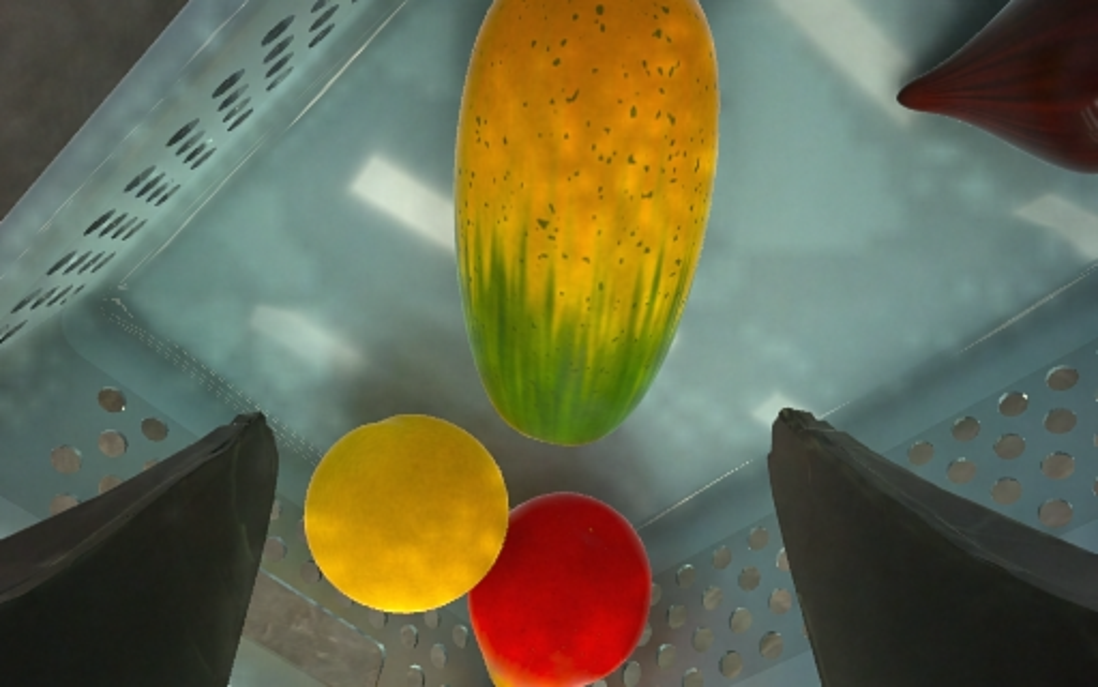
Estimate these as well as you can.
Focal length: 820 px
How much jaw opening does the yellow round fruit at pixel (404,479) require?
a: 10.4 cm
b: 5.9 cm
b: 5.9 cm
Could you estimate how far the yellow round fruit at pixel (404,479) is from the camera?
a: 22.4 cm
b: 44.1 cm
a: 22.4 cm
